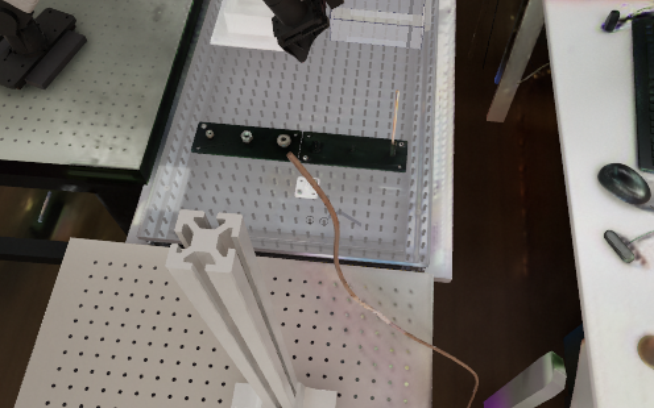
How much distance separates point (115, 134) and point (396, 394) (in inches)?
26.85

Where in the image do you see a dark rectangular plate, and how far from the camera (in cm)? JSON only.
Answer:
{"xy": [314, 146], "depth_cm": 105.1}

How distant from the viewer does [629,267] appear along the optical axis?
3.243 ft

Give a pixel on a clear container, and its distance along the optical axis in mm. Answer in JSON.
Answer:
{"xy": [392, 28], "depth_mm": 1135}

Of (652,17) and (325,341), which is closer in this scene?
(325,341)

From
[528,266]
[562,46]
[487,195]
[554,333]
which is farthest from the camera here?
[487,195]

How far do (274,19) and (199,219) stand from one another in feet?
2.493

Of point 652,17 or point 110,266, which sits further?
point 652,17

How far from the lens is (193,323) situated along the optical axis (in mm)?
905

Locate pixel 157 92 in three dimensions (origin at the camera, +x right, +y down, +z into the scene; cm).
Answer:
(-32.5, -21.5, 111.2)

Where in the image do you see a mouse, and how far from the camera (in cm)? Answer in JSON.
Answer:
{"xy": [620, 179], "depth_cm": 103.7}

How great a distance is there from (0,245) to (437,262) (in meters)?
1.233

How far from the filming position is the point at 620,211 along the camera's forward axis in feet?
3.427

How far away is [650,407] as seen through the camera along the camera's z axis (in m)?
0.873

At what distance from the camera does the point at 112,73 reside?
1.138m

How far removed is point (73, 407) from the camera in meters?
0.849

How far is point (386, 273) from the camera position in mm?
937

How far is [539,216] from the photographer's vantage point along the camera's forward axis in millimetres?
1834

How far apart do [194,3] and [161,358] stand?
76.9cm

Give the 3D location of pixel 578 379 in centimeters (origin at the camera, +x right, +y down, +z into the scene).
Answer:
(46.9, 32.9, 102.1)
